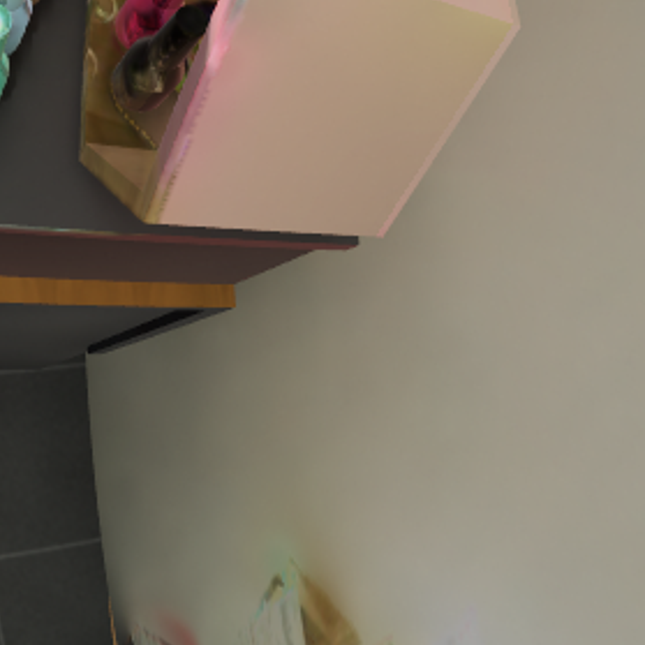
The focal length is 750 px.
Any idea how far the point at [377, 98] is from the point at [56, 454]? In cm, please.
116.6

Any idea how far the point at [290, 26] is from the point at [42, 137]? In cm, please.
18.1

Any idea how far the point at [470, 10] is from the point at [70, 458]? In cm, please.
120.8

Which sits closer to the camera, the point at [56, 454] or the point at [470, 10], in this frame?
point at [470, 10]

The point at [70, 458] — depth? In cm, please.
127.8

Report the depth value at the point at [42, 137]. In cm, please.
34.5

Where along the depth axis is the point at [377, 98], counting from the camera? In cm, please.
25.6

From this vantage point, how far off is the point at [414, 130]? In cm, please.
27.7

